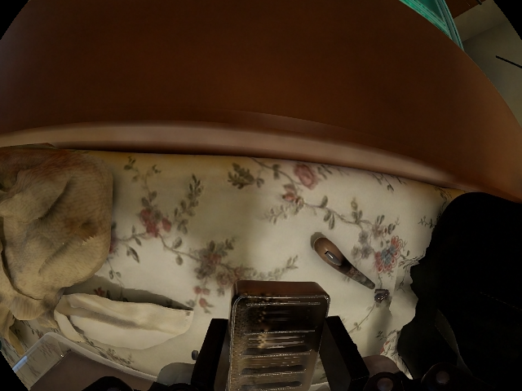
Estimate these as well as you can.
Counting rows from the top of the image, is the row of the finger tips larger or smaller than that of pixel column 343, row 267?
larger
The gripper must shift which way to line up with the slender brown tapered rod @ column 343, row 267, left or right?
right
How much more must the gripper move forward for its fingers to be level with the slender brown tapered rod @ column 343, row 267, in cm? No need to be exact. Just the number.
9
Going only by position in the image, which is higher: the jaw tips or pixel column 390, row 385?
the jaw tips
